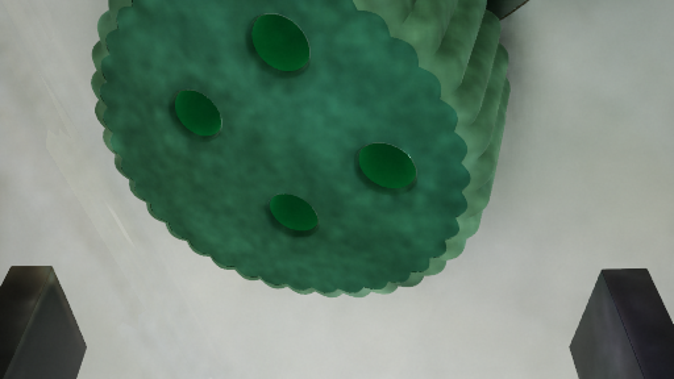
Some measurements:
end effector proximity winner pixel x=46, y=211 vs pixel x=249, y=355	pixel x=46, y=211
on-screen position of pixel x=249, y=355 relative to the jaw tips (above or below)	below
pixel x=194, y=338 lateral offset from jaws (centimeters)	6.1 left
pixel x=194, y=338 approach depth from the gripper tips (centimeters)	8.6
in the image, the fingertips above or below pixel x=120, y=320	above
